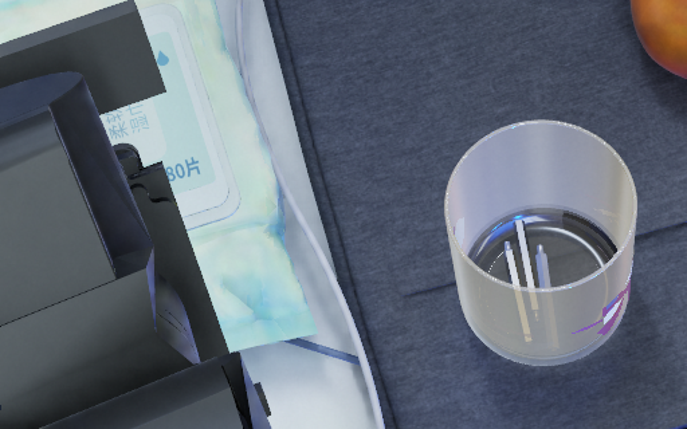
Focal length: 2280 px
[INFO] depth at the surface at 4,199: 55.9cm
[INFO] the surface at 24,125-to-clear cup at 534,168 depth gap: 42.3cm
[INFO] the hexagonal rod at 518,231 z-depth: 101.8cm
[INFO] distance the clear cup at 534,168 to the hexagonal rod at 518,231: 4.1cm
